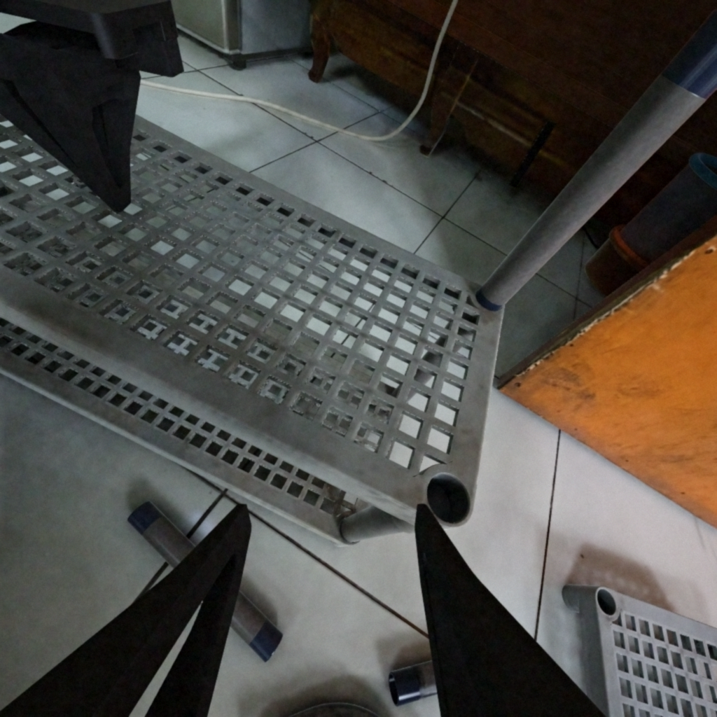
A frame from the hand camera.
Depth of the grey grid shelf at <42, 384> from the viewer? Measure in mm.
Roughly 333 millimeters
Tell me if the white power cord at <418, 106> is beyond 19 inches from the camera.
Yes
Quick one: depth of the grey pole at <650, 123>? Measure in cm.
Roughly 15.4 centimeters
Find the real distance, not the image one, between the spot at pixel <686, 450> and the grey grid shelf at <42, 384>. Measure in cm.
Roughly 82.7 centimeters
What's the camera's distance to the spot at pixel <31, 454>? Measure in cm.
Roughly 33.1 centimeters
